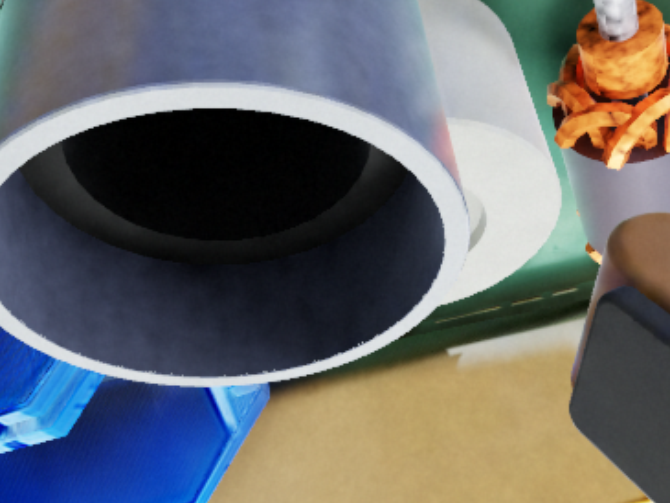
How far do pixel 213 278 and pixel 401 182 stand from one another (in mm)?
41

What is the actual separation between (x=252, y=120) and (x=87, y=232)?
0.142 feet

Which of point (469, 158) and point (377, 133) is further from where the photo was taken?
point (469, 158)

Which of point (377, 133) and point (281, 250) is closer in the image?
point (377, 133)

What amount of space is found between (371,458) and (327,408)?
1.22 inches

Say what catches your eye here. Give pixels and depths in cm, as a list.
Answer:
- grey motor housing (294, 228): 15.3 cm
- rotor (665, 133): 22.3 cm

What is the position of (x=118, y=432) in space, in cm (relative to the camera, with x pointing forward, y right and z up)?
(37.1, -9.7, -8.1)

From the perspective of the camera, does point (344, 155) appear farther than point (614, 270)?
Yes

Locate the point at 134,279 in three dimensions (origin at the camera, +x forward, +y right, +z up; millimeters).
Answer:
(151, -37, -5)

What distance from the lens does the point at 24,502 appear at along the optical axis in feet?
1.21

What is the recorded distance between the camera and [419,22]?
12.8 centimetres

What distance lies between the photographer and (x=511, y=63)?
222 mm

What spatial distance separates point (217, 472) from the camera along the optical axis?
349mm

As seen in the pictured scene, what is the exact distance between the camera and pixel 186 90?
91mm

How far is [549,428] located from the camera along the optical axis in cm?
33.1

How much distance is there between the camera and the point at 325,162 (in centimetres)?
15.5

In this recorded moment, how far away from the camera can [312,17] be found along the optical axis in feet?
0.33

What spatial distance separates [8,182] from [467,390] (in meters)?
0.26
